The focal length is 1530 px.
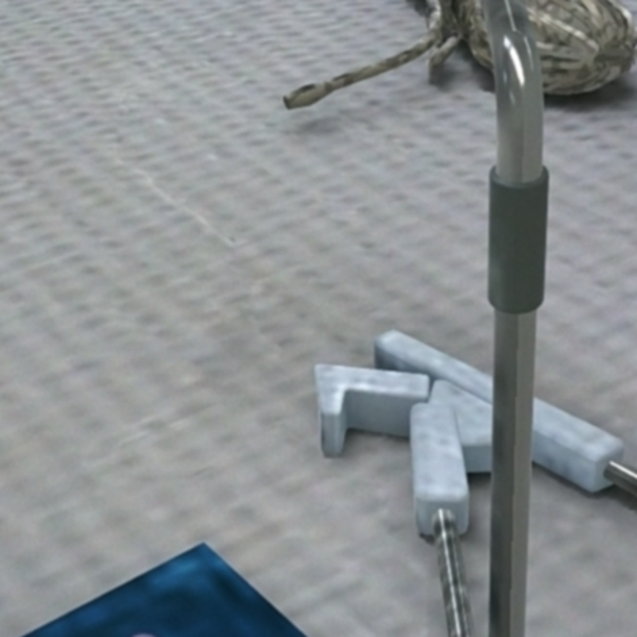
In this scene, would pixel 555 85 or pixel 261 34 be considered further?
pixel 261 34

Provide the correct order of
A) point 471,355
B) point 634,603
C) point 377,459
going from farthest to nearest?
point 471,355
point 377,459
point 634,603

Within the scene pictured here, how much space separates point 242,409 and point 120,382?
34 millimetres

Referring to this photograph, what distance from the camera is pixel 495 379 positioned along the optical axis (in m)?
0.191

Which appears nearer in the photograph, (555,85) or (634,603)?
(634,603)

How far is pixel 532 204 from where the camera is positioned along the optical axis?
174mm

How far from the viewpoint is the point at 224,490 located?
0.348m

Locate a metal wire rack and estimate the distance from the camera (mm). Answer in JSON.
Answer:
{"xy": [456, 406], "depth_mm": 353}

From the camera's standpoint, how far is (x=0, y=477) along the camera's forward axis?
0.356 m

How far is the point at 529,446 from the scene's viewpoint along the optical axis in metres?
0.197

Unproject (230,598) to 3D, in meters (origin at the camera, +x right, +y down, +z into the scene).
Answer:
(-0.015, 0.049, 0.265)

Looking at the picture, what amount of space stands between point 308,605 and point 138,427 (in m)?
0.076

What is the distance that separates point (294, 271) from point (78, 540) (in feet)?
0.394

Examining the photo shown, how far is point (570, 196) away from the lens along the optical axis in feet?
1.502

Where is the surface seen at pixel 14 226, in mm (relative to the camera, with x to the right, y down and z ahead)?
(-91, -28, 456)

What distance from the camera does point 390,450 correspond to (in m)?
0.359

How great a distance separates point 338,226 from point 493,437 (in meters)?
0.255

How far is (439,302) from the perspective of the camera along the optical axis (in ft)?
1.349
